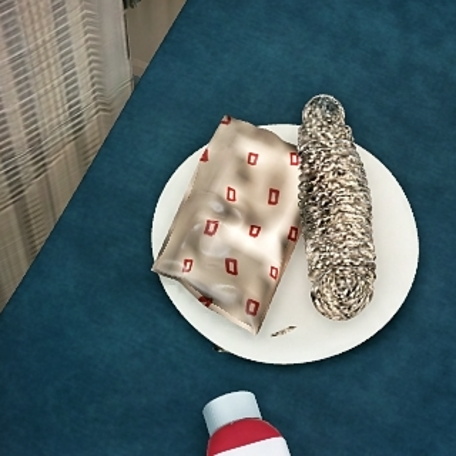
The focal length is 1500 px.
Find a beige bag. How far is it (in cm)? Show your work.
Pixel: (242, 200)
Edges: (183, 198), (294, 247)
Apparent size = √((294 - 183)² + (247 - 198)²) = 121 px
True size ≈ 9.3 cm
Depth = focal length · true size / apparent size = 1500 · 9.3 / 121 = 115.3 cm
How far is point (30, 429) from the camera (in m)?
1.095
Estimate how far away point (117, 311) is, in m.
1.142
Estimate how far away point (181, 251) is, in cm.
112.1
